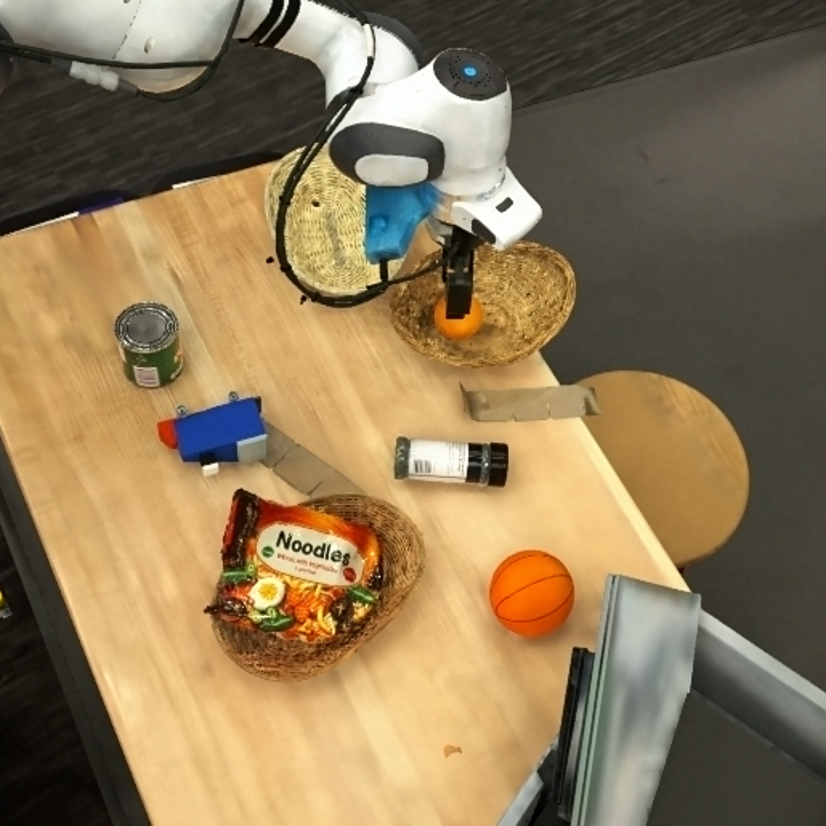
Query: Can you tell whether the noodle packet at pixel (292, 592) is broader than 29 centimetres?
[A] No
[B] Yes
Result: [A] No
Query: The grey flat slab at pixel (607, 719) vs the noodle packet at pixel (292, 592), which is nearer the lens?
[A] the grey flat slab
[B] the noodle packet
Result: [A] the grey flat slab
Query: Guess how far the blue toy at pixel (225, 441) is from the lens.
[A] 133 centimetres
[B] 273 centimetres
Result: [A] 133 centimetres
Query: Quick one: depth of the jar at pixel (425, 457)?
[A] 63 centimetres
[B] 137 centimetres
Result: [B] 137 centimetres
